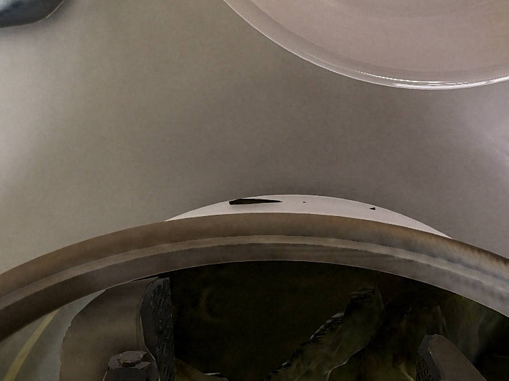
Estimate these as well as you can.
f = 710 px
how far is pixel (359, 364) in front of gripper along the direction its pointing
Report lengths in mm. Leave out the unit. 26
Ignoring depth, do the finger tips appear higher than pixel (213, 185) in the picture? No.
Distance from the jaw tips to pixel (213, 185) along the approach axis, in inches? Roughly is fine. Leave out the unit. 3
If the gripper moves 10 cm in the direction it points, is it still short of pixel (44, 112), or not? No.
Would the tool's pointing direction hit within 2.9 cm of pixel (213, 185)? No.
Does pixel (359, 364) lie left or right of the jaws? right
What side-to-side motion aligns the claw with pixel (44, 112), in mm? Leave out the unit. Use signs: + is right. -94
